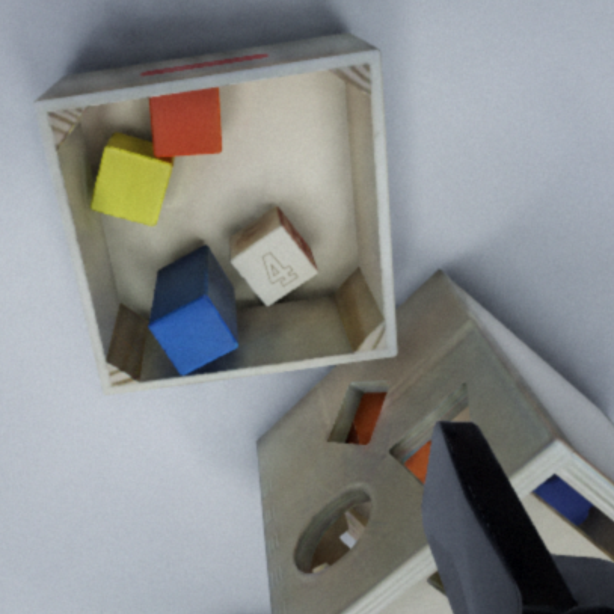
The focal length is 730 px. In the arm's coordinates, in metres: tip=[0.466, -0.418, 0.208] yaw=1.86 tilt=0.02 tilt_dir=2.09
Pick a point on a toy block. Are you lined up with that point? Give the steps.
Toy block: pixel (276, 242)
Going straight down, the gripper lands at: (198, 151)
Offset right in the picture ≈ 0.035 m
Offset up in the picture ≈ -0.042 m
Picture right, in the arm's axes = (cos(yaw), sin(yaw)) = (cos(1.86), sin(1.86)) = (-0.285, 0.958)
Picture up, in the arm's axes = (-sin(yaw), cos(yaw)) = (-0.958, -0.285)
Move = offset right * picture right + offset up * picture up = 0.035 * (-0.285, 0.958) + (-0.042) * (-0.958, -0.285) = (0.030, 0.046) m
New position = tip + move = (0.466, -0.418) + (0.030, 0.046) = (0.496, -0.372) m
Length of the move = sqrt(0.030^2 + 0.046^2) = 0.055 m
Lined up (within 0.02 m)? 0.055 >= 0.02, so no
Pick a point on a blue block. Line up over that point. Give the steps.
Blue block: pixel (192, 308)
Going straight down, the gripper lands at: (198, 151)
Offset right in the picture ≈ -0.003 m
Offset up in the picture ≈ -0.060 m
Picture right, in the arm's axes = (cos(yaw), sin(yaw)) = (cos(1.86), sin(1.86)) = (-0.285, 0.958)
Picture up, in the arm's axes = (-sin(yaw), cos(yaw)) = (-0.958, -0.285)
Move = offset right * picture right + offset up * picture up = -0.003 * (-0.285, 0.958) + (-0.060) * (-0.958, -0.285) = (0.058, 0.014) m
New position = tip + move = (0.466, -0.418) + (0.058, 0.014) = (0.524, -0.404) m
Length of the move = sqrt(0.058^2 + 0.014^2) = 0.060 m
Lined up before the move (within 0.02 m)? 0.060 >= 0.02, so no
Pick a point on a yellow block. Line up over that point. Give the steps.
Yellow block: pixel (119, 184)
Going straight down, the gripper lands at: (198, 151)
Offset right in the picture ≈ -0.035 m
Offset up in the picture ≈ -0.015 m
Picture right, in the arm's axes = (cos(yaw), sin(yaw)) = (cos(1.86), sin(1.86)) = (-0.285, 0.958)
Picture up, in the arm's axes = (-sin(yaw), cos(yaw)) = (-0.958, -0.285)
Move = offset right * picture right + offset up * picture up = -0.035 * (-0.285, 0.958) + (-0.015) * (-0.958, -0.285) = (0.024, -0.029) m
New position = tip + move = (0.466, -0.418) + (0.024, -0.029) = (0.490, -0.447) m
Length of the move = sqrt(0.024^2 + (-0.029)^2) = 0.038 m
Lined up before the move (within 0.02 m)? 0.038 >= 0.02, so no
